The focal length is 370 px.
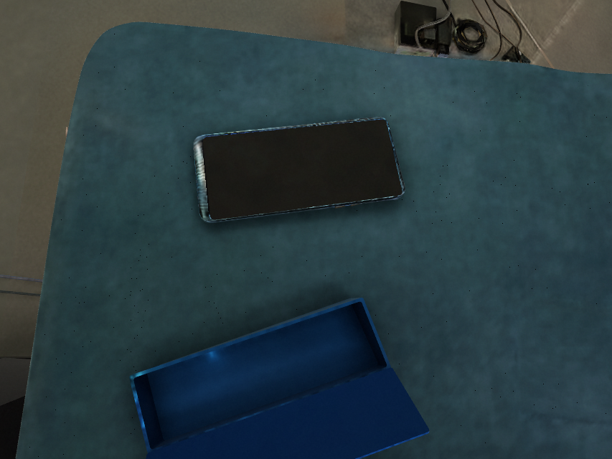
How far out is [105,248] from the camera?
0.275 m

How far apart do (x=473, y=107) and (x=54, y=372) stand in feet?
1.329

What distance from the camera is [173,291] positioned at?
276mm

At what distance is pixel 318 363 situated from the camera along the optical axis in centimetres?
27.9

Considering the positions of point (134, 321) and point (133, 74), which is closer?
point (134, 321)

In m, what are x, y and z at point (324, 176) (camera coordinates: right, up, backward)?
(0.015, 0.044, -0.302)

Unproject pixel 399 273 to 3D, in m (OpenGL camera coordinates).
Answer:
(0.076, -0.036, -0.305)

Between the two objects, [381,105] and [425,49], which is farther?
[425,49]

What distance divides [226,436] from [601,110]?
1.435 ft

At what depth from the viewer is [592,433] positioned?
30.1 centimetres

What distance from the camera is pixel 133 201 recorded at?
0.936ft

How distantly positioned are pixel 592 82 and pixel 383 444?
1.292ft

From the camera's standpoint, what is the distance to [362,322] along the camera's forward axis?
28.0cm

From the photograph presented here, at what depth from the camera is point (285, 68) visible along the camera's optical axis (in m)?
0.327

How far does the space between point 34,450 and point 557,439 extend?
384 millimetres

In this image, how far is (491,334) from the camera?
1.003 ft
